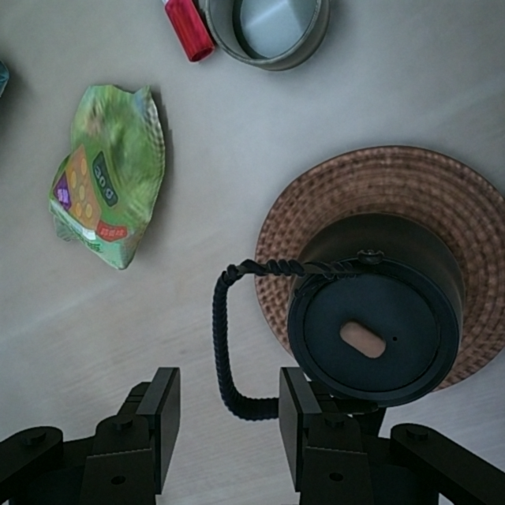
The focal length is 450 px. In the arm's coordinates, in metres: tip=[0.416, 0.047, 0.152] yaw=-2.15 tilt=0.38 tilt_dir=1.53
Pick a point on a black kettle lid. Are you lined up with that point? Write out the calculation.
Black kettle lid: pixel (370, 341)
Spot straight below the gripper: (288, 298)
Error right in the image ≈ 0.044 m
Error up in the image ≈ -0.007 m
Image right, in the arm's axes = (cos(yaw), sin(yaw)) = (cos(-2.15), sin(-2.15)) = (-0.547, -0.837)
Image up, in the arm's axes = (-sin(yaw), cos(yaw)) = (0.837, -0.547)
Move = error right * image right + error up * image up = 0.044 * (-0.547, -0.837) + (-0.007) * (0.837, -0.547) = (-0.030, -0.033) m
New position = tip + move = (0.416, 0.047) + (-0.030, -0.033) = (0.386, 0.014) m
Distance to move = sqrt((-0.030)^2 + (-0.033)^2) = 0.045 m
Lined up (within 0.02 m)? 0.045 >= 0.02, so no
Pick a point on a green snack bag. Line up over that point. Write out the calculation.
Green snack bag: pixel (111, 162)
Spot straight below the gripper: (288, 298)
Error right in the image ≈ -0.122 m
Error up in the image ≈ 0.060 m
Image right, in the arm's axes = (cos(yaw), sin(yaw)) = (cos(-2.15), sin(-2.15)) = (-0.547, -0.837)
Image up, in the arm's axes = (-sin(yaw), cos(yaw)) = (0.837, -0.547)
Move = error right * image right + error up * image up = -0.122 * (-0.547, -0.837) + 0.060 * (0.837, -0.547) = (0.117, 0.069) m
New position = tip + move = (0.416, 0.047) + (0.117, 0.069) = (0.533, 0.116) m
Distance to move = sqrt(0.117^2 + 0.069^2) = 0.136 m
Lined up already (within 0.02 m)? 0.136 >= 0.02, so no
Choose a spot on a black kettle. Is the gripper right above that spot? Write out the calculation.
Black kettle: pixel (438, 278)
Spot straight below the gripper: (288, 298)
Error right in the image ≈ 0.070 m
Error up in the image ≈ 0.023 m
Image right, in the arm's axes = (cos(yaw), sin(yaw)) = (cos(-2.15), sin(-2.15)) = (-0.547, -0.837)
Image up, in the arm's axes = (-sin(yaw), cos(yaw)) = (0.837, -0.547)
Move = error right * image right + error up * image up = 0.070 * (-0.547, -0.837) + 0.023 * (0.837, -0.547) = (-0.019, -0.071) m
New position = tip + move = (0.416, 0.047) + (-0.019, -0.071) = (0.397, -0.024) m
Distance to move = sqrt((-0.019)^2 + (-0.071)^2) = 0.073 m
Lined up (within 0.02 m)? 0.073 >= 0.02, so no
